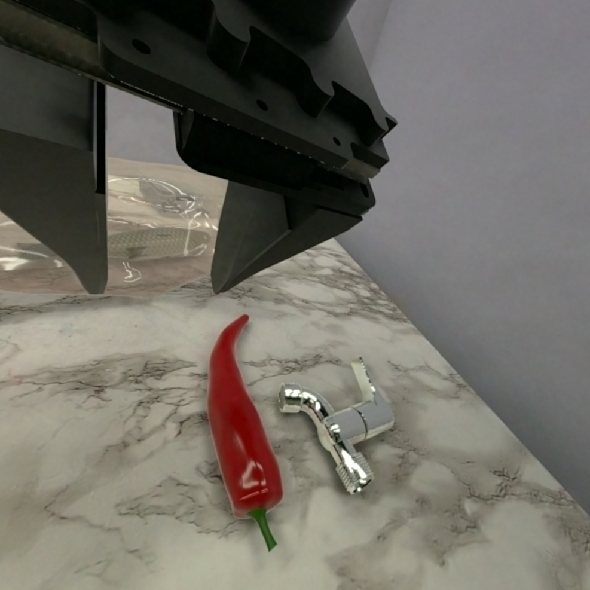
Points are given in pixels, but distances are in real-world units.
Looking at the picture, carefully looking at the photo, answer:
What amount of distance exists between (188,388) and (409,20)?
0.688 metres

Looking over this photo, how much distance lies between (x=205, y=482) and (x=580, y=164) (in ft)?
1.383

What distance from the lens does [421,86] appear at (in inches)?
17.27

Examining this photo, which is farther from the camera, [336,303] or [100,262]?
[336,303]

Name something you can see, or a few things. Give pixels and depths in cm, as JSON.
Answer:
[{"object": "small chrome water tap", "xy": [332, 432], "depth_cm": 18.4}, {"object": "red fake chili pepper", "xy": [246, 464], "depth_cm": 14.7}]

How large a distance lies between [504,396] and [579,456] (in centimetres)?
7.1

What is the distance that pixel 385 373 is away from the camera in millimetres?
282

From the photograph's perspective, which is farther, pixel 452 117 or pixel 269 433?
pixel 452 117

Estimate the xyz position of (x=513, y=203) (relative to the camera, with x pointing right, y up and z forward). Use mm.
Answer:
(255, 107, 308)

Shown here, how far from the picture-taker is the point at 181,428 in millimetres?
179

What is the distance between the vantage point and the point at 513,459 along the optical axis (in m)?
0.237

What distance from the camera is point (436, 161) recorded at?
1.334ft

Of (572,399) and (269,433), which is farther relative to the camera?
(572,399)

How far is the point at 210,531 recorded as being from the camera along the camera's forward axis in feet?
0.465

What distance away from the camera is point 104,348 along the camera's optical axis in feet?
0.695

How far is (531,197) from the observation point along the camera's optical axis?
292 mm

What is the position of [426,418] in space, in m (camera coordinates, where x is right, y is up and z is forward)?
(0.123, -0.116, 0.247)

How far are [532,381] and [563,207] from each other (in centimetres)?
18.3
